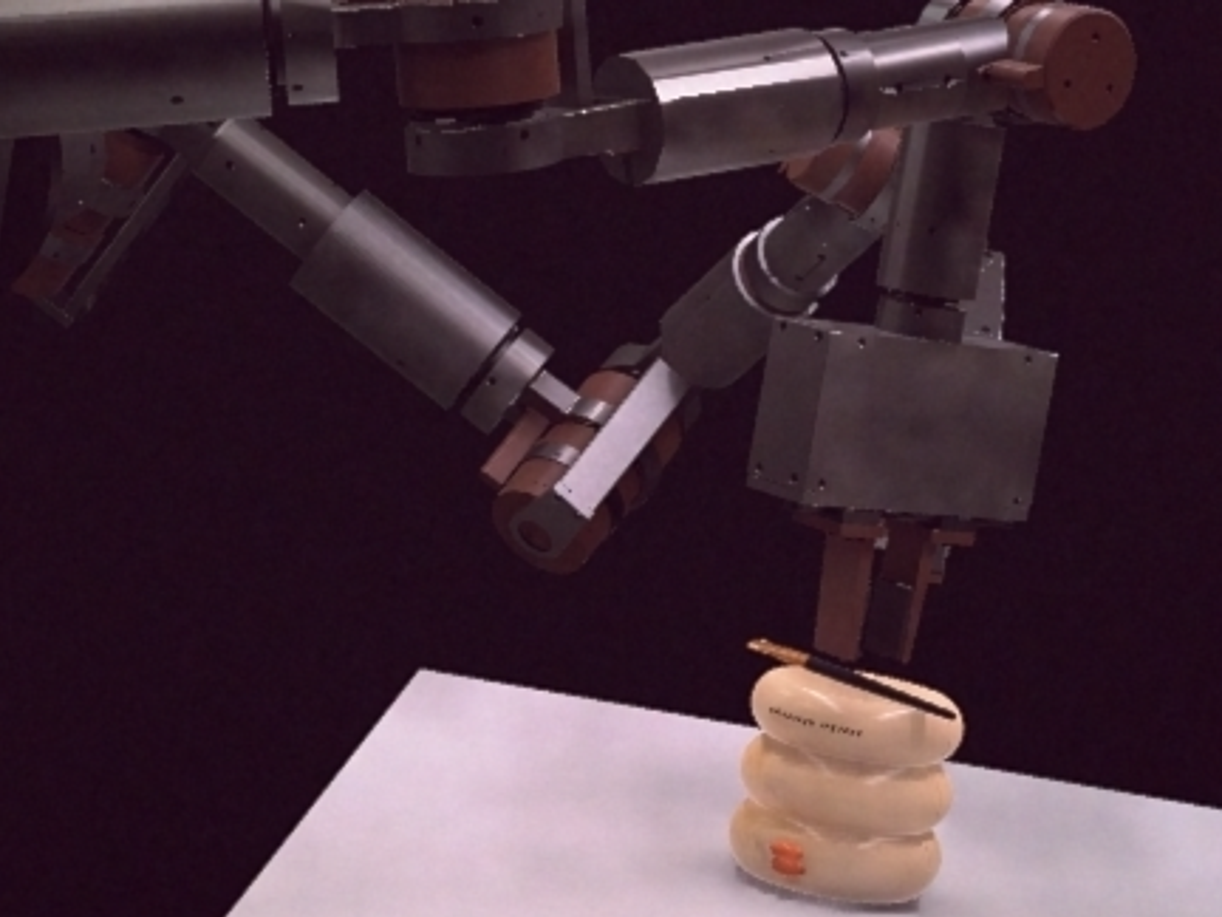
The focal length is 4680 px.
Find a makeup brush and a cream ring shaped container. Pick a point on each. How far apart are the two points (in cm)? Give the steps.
Makeup brush: pixel (787, 652), depth ≈ 229.4 cm
Cream ring shaped container: pixel (841, 785), depth ≈ 221.4 cm
Offset in the image plane ≈ 6.4 cm
Depth offset = 229.4 - 221.4 = 8.0 cm
Straight-line distance = √(offset in the image plane² + depth offset²) = √(6.4² + 8.0²) = 10.2 cm
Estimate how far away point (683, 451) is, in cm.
348.4
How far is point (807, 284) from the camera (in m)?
2.677
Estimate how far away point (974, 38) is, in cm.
214.9
